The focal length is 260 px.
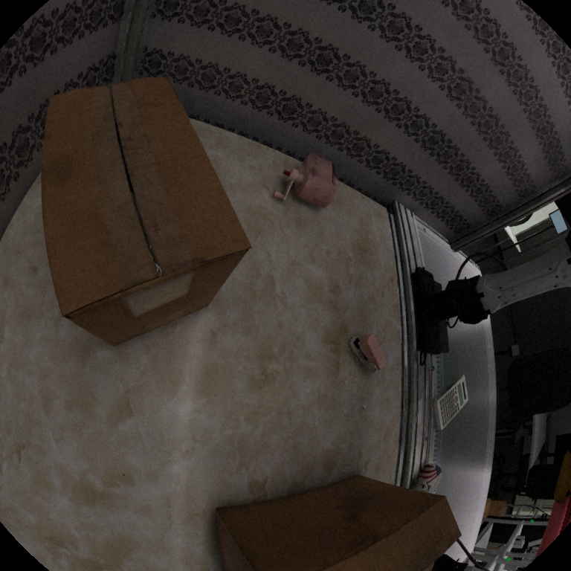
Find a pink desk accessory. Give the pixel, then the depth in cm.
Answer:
[321,186], 41.1 cm

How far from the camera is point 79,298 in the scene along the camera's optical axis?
110 millimetres

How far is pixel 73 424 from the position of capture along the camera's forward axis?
0.186 meters

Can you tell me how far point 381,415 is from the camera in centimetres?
38.5

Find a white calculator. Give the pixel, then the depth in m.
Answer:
(450, 407), 0.465 m

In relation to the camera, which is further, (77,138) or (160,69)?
(160,69)

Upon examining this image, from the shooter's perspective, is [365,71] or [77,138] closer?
[77,138]

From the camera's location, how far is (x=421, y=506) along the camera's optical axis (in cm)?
18.1

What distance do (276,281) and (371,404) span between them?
26.0 centimetres

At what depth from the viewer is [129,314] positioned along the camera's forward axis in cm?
16.6

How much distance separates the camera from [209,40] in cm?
29.1

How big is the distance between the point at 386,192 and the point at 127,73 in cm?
67.7

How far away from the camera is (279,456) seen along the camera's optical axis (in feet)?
0.939

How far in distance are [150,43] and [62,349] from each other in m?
0.532

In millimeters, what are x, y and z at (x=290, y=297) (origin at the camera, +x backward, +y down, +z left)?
(-375, 17, -7)

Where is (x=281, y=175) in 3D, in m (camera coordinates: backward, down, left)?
(-0.455, -0.210, 0.008)

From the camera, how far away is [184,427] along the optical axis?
0.817ft

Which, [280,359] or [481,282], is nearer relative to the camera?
[280,359]

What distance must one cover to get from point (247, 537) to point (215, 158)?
0.531 meters
